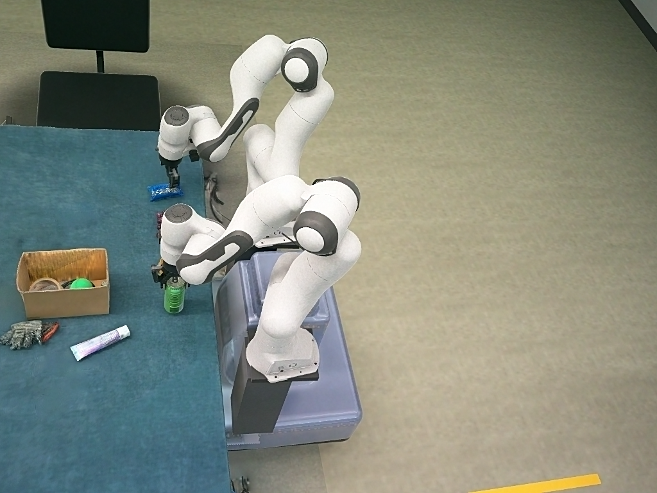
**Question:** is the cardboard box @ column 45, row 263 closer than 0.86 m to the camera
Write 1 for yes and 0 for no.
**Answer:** 0

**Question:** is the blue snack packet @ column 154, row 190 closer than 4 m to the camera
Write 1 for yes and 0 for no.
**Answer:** 1

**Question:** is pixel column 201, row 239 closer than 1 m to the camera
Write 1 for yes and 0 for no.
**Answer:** 0

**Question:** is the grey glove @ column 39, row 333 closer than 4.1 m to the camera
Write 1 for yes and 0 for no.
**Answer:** 1

